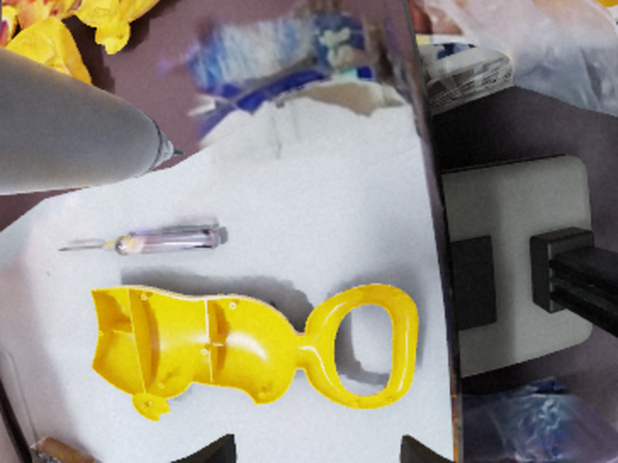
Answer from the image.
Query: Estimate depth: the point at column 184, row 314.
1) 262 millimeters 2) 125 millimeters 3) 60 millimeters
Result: 1
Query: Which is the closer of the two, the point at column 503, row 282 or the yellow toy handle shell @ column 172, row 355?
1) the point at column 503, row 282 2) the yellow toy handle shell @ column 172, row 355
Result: 2
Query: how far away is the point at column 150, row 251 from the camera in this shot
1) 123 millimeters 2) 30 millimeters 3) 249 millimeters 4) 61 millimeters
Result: 3
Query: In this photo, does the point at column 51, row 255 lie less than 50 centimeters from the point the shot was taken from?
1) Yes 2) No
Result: 1
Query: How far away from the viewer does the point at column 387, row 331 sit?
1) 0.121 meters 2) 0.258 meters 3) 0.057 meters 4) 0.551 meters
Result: 2
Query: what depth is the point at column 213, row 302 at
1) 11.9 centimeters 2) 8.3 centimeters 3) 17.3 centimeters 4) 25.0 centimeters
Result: 4
